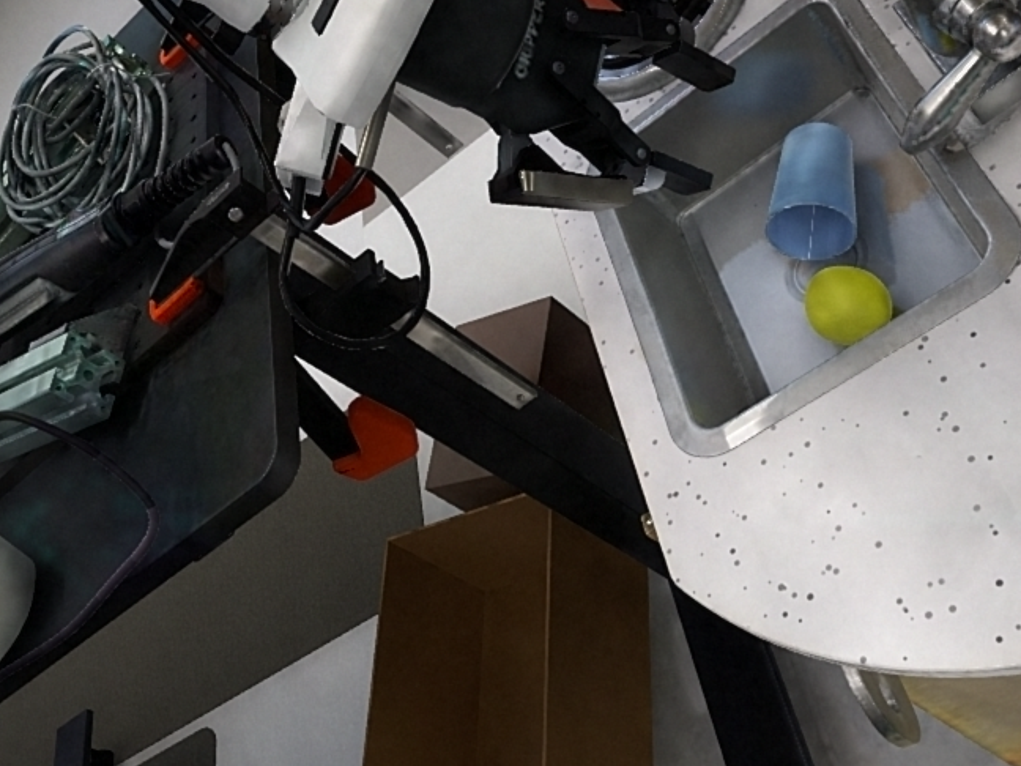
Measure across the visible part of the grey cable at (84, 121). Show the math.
Physical size ≈ 13.7 cm
Edge pixels: (26, 228), (119, 58)
Apparent size = √((119 − 26)² + (228 − 58)²) = 194 px
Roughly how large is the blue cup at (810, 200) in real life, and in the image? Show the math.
Physical size ≈ 7.7 cm
Edge pixels: (810, 123), (810, 259)
Apparent size = 259 − 123 = 136 px
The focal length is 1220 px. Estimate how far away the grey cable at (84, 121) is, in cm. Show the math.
Depth = focal length × physical size ÷ apparent size = 1220 × 13.7 ÷ 194 = 86.2 cm
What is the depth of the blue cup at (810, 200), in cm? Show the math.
Depth = focal length × physical size ÷ apparent size = 1220 × 7.7 ÷ 136 = 69.1 cm
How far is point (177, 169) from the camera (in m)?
0.717
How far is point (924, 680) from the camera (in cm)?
76.0
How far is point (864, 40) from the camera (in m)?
0.645
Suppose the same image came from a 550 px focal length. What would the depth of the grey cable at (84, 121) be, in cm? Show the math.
Depth = focal length × physical size ÷ apparent size = 550 × 13.7 ÷ 194 = 38.8 cm
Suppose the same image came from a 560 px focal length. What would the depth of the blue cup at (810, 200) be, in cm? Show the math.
Depth = focal length × physical size ÷ apparent size = 560 × 7.7 ÷ 136 = 31.7 cm
